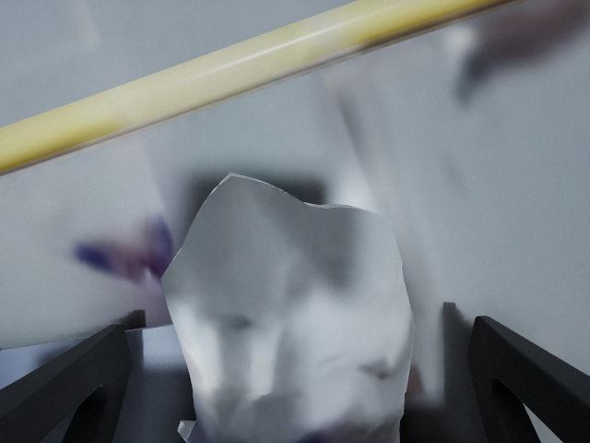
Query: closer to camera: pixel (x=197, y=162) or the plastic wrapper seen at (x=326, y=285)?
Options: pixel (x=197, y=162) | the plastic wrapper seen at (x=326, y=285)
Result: the plastic wrapper seen at (x=326, y=285)
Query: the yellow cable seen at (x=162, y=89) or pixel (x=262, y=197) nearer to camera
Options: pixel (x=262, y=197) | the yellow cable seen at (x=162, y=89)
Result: pixel (x=262, y=197)
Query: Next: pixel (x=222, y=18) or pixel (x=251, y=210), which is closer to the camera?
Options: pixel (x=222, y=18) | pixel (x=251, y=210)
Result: pixel (x=251, y=210)
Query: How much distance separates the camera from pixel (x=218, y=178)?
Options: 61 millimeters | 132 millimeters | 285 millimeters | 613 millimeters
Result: 132 millimeters
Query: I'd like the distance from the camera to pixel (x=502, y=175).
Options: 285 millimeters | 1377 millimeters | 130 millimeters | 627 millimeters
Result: 130 millimeters
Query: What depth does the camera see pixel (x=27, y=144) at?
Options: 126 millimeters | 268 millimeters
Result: 126 millimeters
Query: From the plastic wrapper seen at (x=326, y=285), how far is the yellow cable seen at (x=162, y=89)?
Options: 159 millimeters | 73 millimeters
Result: 73 millimeters
